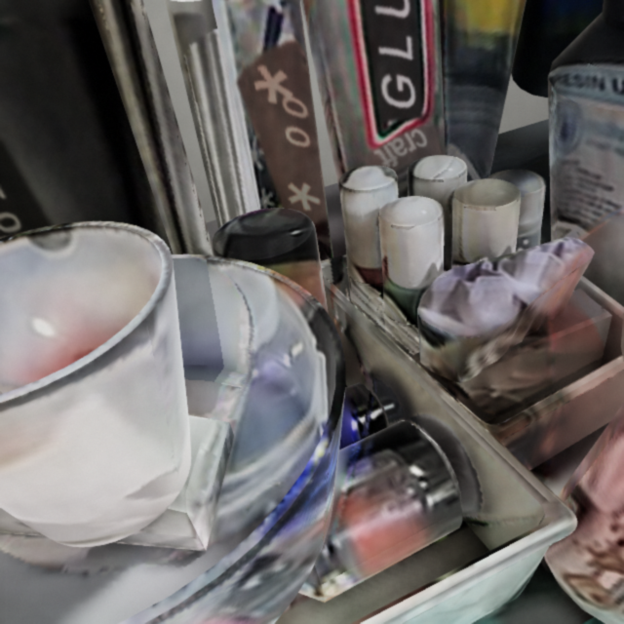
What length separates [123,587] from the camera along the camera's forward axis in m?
0.09

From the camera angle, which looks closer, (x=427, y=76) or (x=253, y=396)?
(x=253, y=396)

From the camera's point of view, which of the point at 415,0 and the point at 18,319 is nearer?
the point at 18,319

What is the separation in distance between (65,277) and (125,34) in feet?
0.21

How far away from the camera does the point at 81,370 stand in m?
0.07

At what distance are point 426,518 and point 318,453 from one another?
4.8cm

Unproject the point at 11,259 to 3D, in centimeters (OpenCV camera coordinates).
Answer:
(-5.1, -0.9, 9.5)

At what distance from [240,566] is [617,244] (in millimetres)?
133

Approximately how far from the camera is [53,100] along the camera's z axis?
0.13 meters

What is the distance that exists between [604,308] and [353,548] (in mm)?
94

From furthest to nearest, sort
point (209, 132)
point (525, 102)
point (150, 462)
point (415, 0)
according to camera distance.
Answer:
point (525, 102) → point (209, 132) → point (415, 0) → point (150, 462)

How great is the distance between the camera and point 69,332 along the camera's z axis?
0.338 ft

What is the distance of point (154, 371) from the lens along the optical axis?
0.08 m

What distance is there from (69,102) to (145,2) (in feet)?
0.44

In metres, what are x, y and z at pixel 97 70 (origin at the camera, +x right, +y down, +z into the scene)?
(-0.051, -0.058, 0.135)

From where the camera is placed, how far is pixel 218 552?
0.10 metres

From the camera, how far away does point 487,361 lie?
0.14m

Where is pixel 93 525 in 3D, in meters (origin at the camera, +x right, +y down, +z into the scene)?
(-0.033, 0.032, 0.086)

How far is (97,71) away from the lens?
136 mm

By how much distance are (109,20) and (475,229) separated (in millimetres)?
98

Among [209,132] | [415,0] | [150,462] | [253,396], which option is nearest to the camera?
[150,462]

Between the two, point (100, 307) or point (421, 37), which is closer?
point (100, 307)

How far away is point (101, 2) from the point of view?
0.12m
